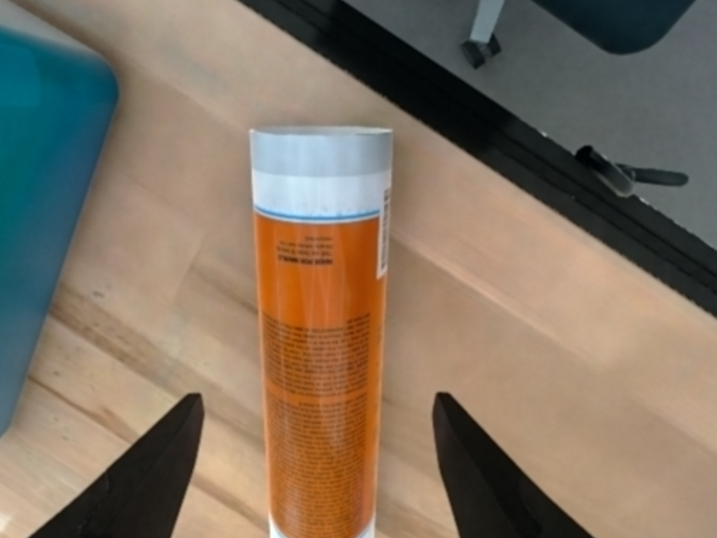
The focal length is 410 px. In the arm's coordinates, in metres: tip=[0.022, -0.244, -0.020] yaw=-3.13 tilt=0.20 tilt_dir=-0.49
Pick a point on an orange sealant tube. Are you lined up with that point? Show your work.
Orange sealant tube: at (336, 339)
Where the gripper would land: (321, 381)
Offset right in the image ≈ 0.005 m
Offset up in the image ≈ 0.016 m
Image right, in the arm's axes = (cos(yaw), sin(yaw)) = (cos(-3.13), sin(-3.13)) = (-1.000, -0.012)
Image up, in the arm's axes = (-sin(yaw), cos(yaw)) = (0.012, -1.000)
Move = offset right × image right + offset up × image up = 0.005 × (-1.000, -0.012) + 0.016 × (0.012, -1.000) = (-0.005, -0.016) m
Goal = tip + move = (0.022, -0.244) + (-0.005, -0.016) = (0.017, -0.260) m
Length of the move = √((-0.005)² + (-0.016)²) = 0.017 m
Lined up (within 0.02 m)? 0.017 < 0.02, so yes
